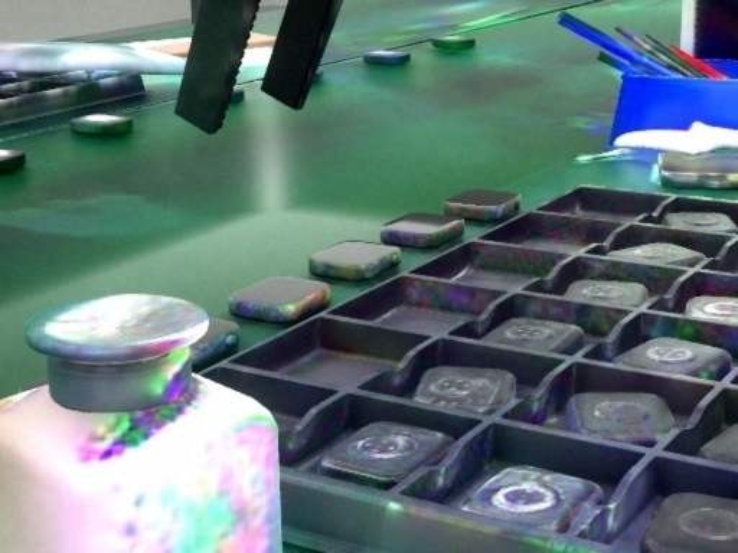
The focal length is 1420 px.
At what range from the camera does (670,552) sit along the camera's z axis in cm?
43.7

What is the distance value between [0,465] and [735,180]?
27.29 inches

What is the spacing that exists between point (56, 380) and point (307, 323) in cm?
28.9

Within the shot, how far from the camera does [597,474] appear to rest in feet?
1.666

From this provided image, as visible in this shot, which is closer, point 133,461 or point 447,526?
point 133,461

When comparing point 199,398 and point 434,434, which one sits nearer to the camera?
point 199,398

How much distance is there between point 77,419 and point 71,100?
1.020 metres

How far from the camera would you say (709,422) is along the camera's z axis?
54.4 cm

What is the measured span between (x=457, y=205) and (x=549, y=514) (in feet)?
1.455

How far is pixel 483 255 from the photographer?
0.775m

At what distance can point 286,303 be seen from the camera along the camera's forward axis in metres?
0.695

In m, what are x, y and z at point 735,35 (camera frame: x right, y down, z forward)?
(0.297, -0.196, 1.150)

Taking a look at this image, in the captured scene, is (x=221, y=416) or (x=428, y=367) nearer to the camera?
(x=221, y=416)

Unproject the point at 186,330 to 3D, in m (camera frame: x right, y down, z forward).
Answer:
(-0.046, 0.014, 0.359)

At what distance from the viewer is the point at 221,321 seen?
66.8 centimetres

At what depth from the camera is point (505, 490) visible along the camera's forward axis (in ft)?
1.570

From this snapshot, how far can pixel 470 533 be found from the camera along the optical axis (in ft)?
1.464

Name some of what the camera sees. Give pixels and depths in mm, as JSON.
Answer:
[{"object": "compartment tray", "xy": [87, 90], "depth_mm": 1354}, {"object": "rounded square block", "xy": [407, 235], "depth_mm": 825}]
